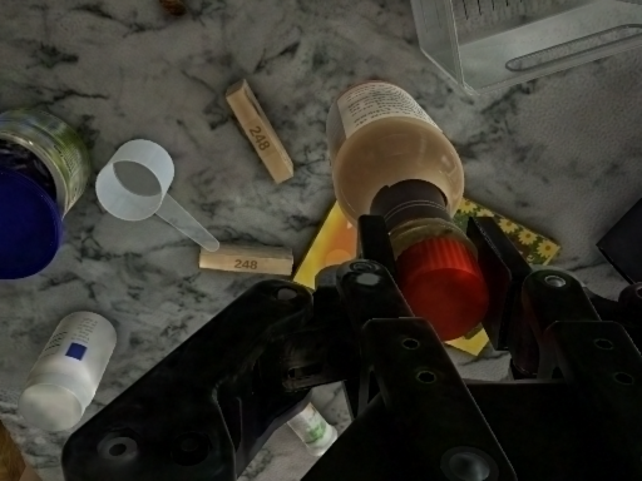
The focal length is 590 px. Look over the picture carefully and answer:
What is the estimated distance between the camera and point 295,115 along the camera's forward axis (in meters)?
0.451

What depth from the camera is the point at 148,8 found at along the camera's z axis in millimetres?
412

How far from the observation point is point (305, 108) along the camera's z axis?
0.449 metres

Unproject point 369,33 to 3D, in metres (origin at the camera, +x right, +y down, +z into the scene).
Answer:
(0.035, -0.150, 0.428)

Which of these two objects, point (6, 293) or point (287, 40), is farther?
point (6, 293)

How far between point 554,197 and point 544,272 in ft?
1.300

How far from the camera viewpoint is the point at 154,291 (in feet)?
1.682

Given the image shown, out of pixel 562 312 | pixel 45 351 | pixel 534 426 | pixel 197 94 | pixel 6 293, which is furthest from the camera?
pixel 6 293

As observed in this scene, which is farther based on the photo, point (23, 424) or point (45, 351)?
point (23, 424)

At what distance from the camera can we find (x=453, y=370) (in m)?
0.090

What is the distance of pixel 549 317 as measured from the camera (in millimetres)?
113

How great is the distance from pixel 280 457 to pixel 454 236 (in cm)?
51.2

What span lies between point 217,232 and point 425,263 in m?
0.366

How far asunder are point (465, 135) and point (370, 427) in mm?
408

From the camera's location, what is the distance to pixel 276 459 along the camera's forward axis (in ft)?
1.995

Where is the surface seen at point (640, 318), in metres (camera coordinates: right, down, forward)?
(0.064, 0.016, 0.118)

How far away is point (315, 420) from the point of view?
1.823 feet
